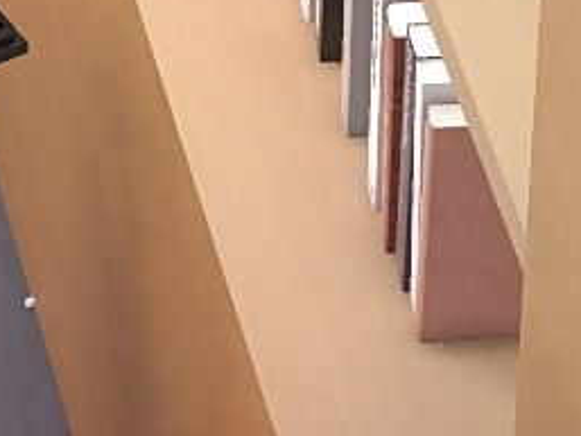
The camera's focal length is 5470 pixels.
Measured from the camera, point (96, 35) is 16 ft away.
The camera sees point (340, 163) at a depth of 14 ft.
From the lens, point (89, 35) is about 16 ft away.
